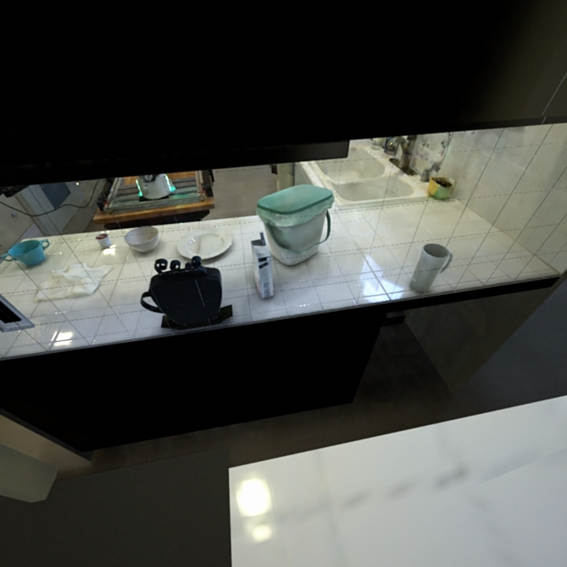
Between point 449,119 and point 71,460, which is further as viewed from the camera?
point 71,460

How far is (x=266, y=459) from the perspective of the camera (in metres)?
1.35

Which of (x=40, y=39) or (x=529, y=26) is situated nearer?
(x=40, y=39)

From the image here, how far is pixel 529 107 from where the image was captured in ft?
1.69

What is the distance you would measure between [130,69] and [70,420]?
1265 mm

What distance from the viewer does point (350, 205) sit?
4.305 ft

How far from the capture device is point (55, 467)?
1325 mm

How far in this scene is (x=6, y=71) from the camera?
360mm

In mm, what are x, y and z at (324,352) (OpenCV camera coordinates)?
(160, 267, 1049)

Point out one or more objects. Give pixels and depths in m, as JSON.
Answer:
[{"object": "black table clock", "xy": [173, 289], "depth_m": 0.676}, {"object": "bin", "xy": [302, 239], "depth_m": 0.931}, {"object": "cylindrical container", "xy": [423, 263], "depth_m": 0.817}, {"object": "carton", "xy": [261, 247], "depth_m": 0.794}, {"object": "white plate", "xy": [212, 242], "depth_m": 1.094}, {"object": "small open container", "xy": [437, 192], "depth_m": 1.333}]

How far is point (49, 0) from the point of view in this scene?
1.067 feet

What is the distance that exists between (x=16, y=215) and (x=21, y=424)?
1810 mm

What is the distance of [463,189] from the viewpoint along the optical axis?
1296mm

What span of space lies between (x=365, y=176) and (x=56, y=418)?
6.979ft

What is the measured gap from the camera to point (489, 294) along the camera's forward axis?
934mm

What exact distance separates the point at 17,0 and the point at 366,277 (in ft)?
3.02

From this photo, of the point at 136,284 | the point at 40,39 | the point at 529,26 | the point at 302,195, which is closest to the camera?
the point at 40,39

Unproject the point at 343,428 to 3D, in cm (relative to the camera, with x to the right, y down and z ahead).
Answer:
(32.0, 77.7, 145.2)
